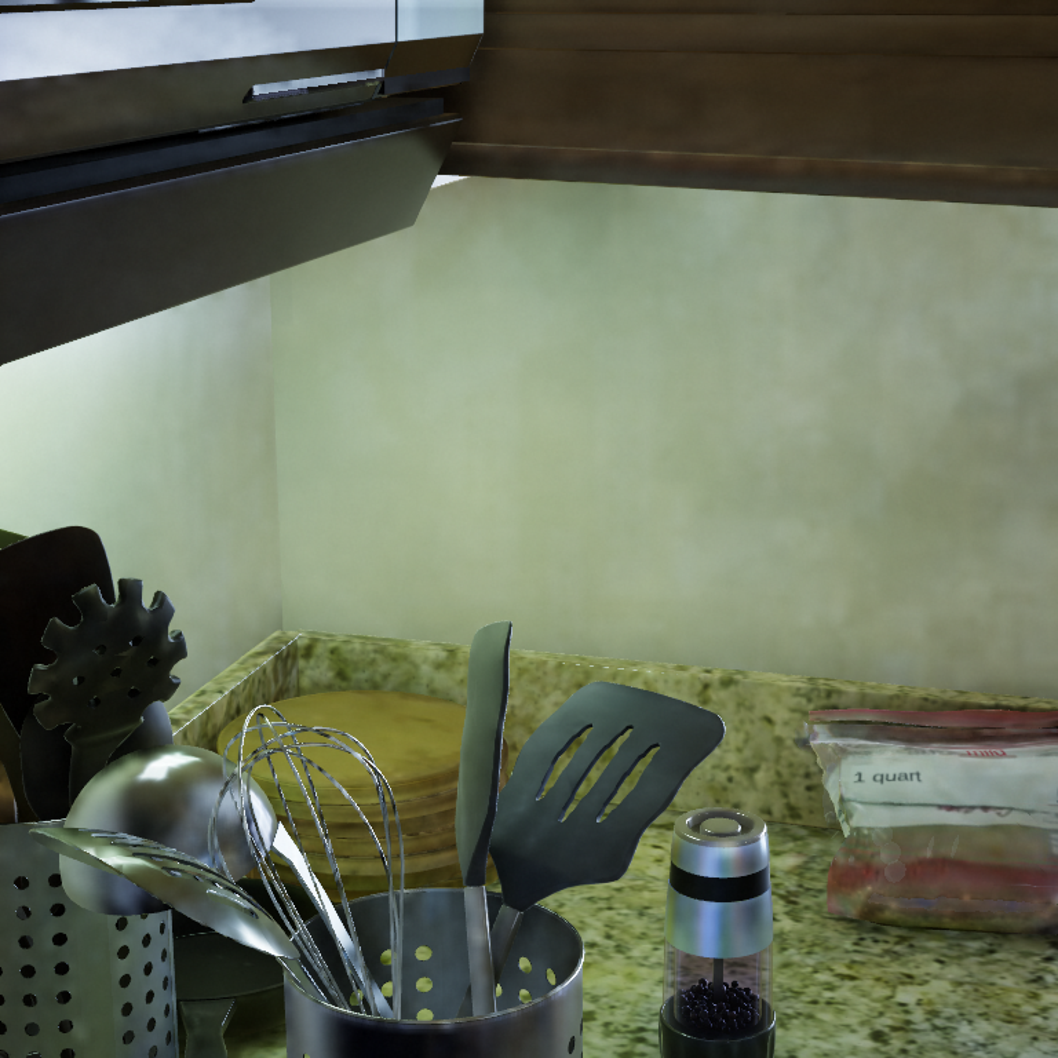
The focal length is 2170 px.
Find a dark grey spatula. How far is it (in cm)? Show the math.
Pixel: (480, 734)
Endpoints: (472, 1001), (487, 625)
Span in pixels = √((487 − 472)² + (1001 − 625)²) = 376 px
Actual span ≈ 15.7 cm
Depth = focal length × actual span ÷ span in pixels = 2170 × 15.7 ÷ 376 = 90.6 cm
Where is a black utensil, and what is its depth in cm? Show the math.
Pixel: (88, 681)
Endpoints: (47, 729), (167, 595)
Span in pixels = √((167 − 47)² + (729 − 595)²) = 180 px
Actual span ≈ 8.0 cm
Depth = focal length × actual span ÷ span in pixels = 2170 × 8.0 ÷ 180 = 96.4 cm
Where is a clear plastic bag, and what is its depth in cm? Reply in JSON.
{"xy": [974, 846], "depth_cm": 128.8}
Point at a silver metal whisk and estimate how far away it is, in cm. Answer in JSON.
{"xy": [394, 949], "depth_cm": 85.8}
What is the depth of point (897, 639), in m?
1.422
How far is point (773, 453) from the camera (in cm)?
141.6
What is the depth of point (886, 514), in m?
1.403
